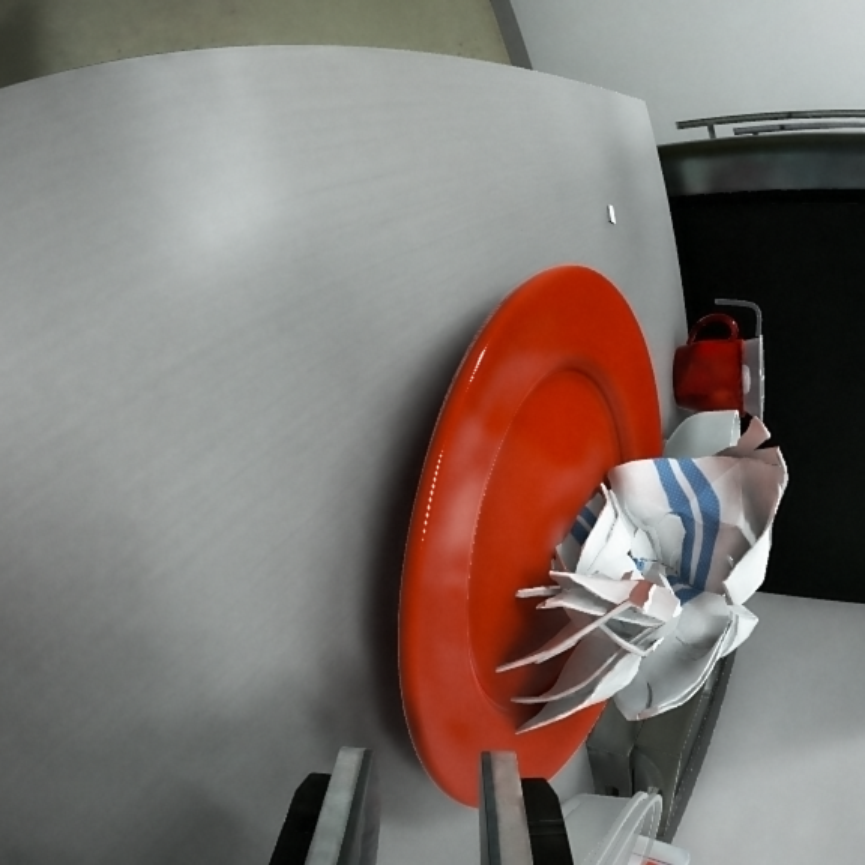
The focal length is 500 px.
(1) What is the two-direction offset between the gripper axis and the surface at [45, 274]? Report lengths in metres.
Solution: In the end effector's frame, pointing the fingers straight at the surface at [45, 274] calls for a shift of 0.080 m to the left and 0.103 m up.
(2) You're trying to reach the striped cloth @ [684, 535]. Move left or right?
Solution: Looks like right.
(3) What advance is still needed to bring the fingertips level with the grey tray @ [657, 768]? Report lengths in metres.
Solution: The grey tray @ [657, 768]: 0.231 m.
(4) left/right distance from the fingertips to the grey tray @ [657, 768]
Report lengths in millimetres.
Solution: 184 mm to the right to line up with the grey tray @ [657, 768].
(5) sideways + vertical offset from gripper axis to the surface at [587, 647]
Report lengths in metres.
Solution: To center the surface at [587, 647] on the tool axis, the gripper moves 0.075 m to the right and 0.063 m down.
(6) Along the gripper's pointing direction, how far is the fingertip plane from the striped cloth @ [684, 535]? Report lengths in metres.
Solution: 0.164 m in the pointing direction.
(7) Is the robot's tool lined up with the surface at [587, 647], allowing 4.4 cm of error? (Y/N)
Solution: N
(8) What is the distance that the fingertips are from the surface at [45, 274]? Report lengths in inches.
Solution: The surface at [45, 274] is 5.2 in away.
